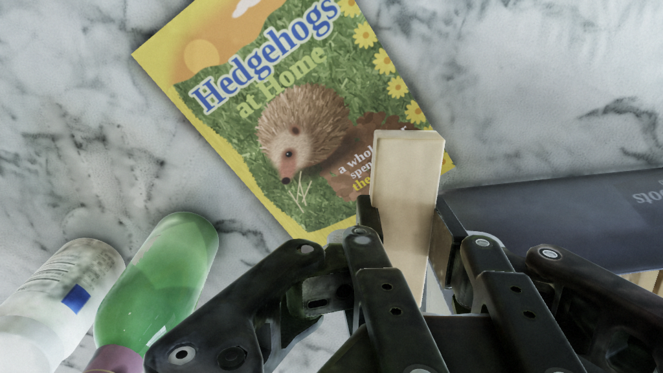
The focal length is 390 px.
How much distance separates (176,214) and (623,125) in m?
0.33

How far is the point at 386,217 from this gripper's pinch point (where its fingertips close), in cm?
1.7

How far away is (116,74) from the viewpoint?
10.03 inches

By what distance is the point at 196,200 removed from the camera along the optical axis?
29.4 centimetres

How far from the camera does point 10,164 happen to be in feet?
0.91

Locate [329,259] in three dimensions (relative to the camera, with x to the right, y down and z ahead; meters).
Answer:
(-0.001, 0.023, 0.123)

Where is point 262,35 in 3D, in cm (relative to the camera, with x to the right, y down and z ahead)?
(-4.2, -9.2, 24.0)

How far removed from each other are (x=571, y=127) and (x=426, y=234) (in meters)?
0.19

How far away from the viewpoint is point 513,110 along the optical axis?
274 millimetres

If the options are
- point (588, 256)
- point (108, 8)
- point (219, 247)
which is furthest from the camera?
point (219, 247)

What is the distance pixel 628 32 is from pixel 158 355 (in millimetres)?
317

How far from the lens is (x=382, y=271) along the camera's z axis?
3.94 inches

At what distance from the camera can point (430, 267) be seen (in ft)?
1.00

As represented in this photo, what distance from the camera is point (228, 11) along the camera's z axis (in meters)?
0.23

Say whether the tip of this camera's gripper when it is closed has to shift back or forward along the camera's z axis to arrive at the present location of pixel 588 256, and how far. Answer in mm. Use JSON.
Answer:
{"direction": "forward", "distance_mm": 34}

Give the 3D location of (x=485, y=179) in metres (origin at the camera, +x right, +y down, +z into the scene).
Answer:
(0.115, -0.005, 0.296)

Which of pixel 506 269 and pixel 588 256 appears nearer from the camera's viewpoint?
pixel 506 269

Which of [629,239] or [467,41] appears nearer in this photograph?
[629,239]

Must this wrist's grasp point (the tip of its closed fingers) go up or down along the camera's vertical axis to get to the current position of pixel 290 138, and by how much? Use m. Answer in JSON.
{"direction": "up", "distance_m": 0.046}

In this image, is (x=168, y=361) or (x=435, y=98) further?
(x=435, y=98)

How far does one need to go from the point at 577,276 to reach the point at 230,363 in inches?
3.68

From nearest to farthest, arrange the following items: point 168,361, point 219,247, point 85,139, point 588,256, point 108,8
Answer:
point 168,361 → point 588,256 → point 108,8 → point 85,139 → point 219,247

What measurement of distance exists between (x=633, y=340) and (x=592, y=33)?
0.22 metres

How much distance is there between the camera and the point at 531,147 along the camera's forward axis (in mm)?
286

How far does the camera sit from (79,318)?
25.2 centimetres

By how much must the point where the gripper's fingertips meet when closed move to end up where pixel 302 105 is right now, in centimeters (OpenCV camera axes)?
(-4.8, -6.6, 8.9)

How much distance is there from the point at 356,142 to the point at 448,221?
0.14 meters
